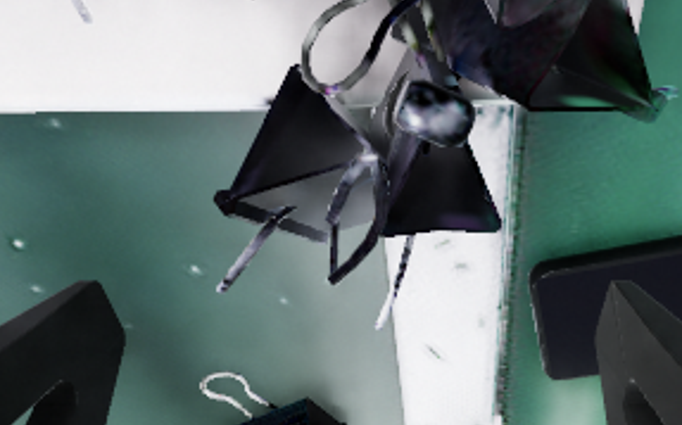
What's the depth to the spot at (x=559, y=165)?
187 millimetres

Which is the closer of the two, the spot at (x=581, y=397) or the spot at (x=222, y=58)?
the spot at (x=222, y=58)

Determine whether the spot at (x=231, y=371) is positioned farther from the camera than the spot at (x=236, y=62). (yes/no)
yes

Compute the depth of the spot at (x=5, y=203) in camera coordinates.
212 millimetres

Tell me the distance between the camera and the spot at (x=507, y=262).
216 millimetres

